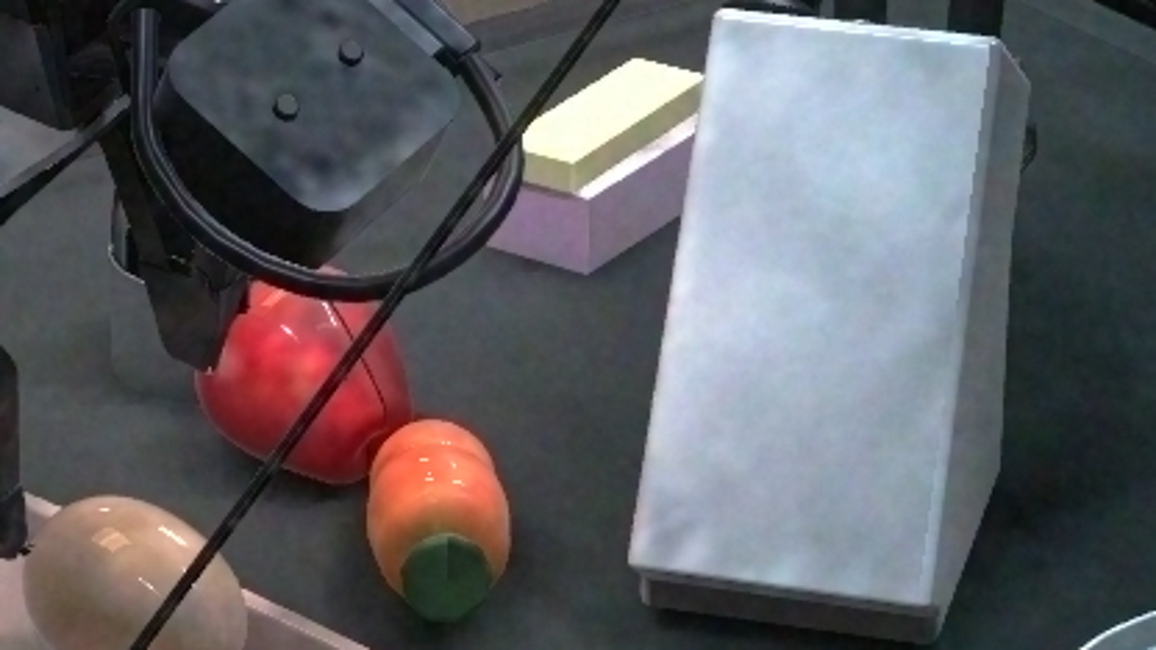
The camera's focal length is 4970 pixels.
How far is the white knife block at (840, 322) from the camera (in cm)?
119.3
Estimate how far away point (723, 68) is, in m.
1.196
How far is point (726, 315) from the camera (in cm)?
118.6
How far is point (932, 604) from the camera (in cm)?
116.9
